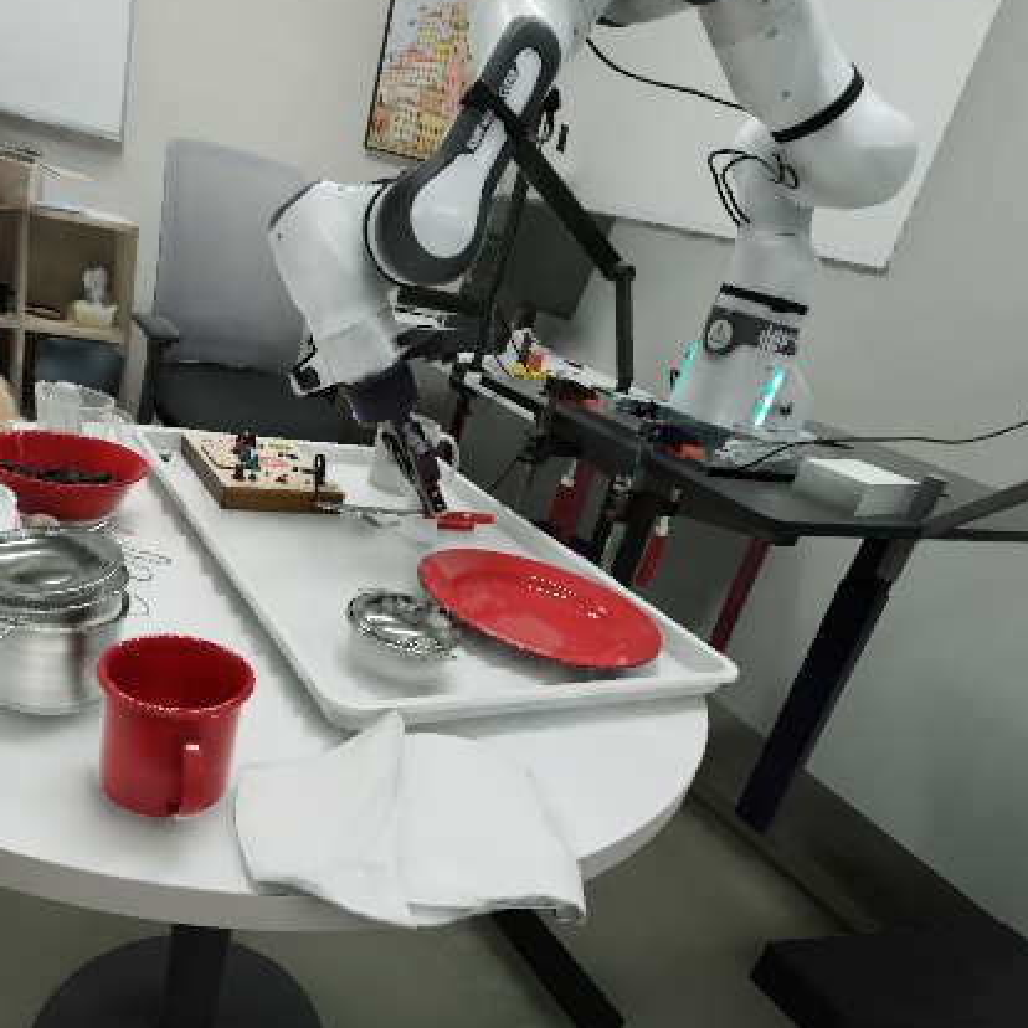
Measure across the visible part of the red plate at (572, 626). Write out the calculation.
True size ≈ 25.4 cm
Edges: (417, 569), (660, 650)
Size in the image = √((660 - 417)² + (650 - 569)²) = 256 px
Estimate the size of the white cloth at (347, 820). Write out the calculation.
True size ≈ 20.8 cm
Edges: (236, 824), (546, 815)
Size in the image = √((546 - 236)² + (824 - 815)²) = 310 px
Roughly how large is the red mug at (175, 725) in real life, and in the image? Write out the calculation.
True size ≈ 11.7 cm
Edges: (175, 633), (175, 816)
Size in the image = 816 - 633 = 183 px
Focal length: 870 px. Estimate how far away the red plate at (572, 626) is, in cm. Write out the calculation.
Depth = focal length × true size / size in the image = 870 × 25.4 / 256 = 86.3 cm
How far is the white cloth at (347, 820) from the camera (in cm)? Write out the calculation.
Depth = focal length × true size / size in the image = 870 × 20.8 / 310 = 58.4 cm
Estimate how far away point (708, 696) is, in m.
2.600
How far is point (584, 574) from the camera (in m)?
1.018
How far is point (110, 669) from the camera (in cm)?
51.9
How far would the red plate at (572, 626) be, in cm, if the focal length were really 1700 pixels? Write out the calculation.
Depth = focal length × true size / size in the image = 1700 × 25.4 / 256 = 168.7 cm
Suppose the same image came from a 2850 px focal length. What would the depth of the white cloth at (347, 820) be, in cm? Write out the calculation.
Depth = focal length × true size / size in the image = 2850 × 20.8 / 310 = 191.2 cm
